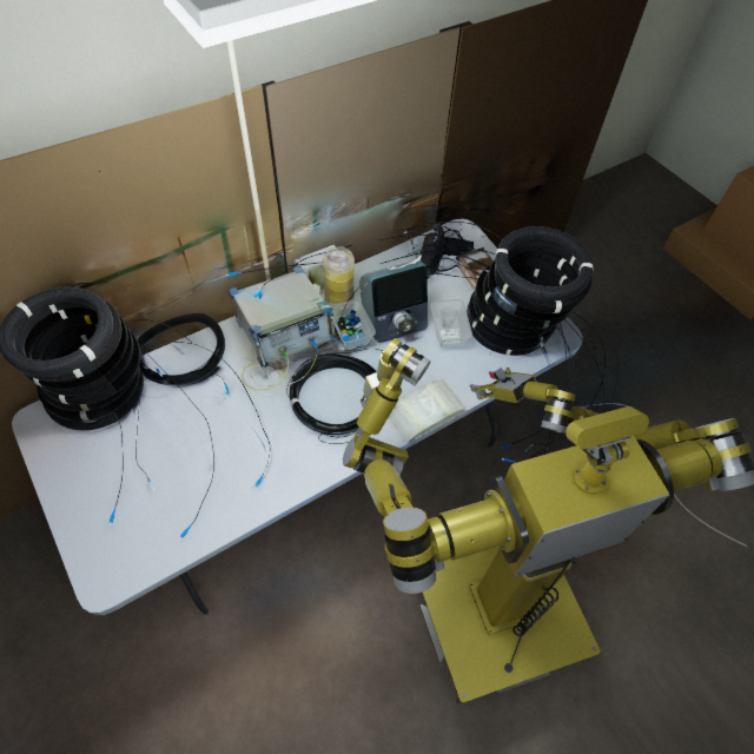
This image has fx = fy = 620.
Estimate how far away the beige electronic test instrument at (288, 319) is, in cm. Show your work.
Physical span ≈ 28.7 cm
Endpoints: (249, 341), (326, 300)
Apparent span = √((326 − 249)² + (341 − 300)²) = 87 px
Distance from the camera = focal length × physical span ÷ apparent span = 620 × 28.7 ÷ 87 = 204.5 cm
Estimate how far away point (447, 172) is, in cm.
243.4
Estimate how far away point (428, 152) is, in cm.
230.1
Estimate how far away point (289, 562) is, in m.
2.488
